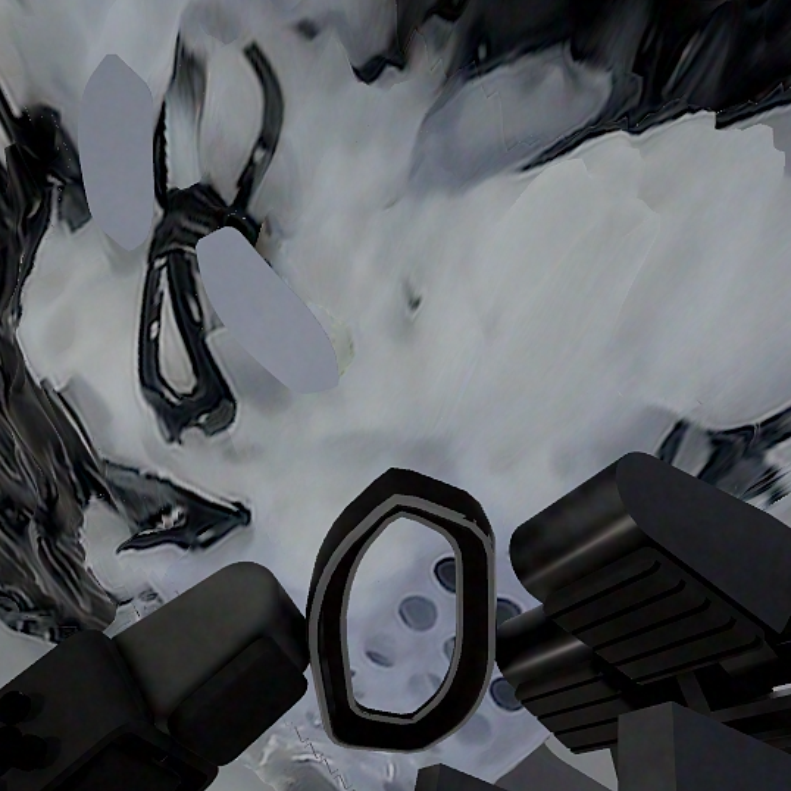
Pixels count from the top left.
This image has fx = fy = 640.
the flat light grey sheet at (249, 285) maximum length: 0.056 meters
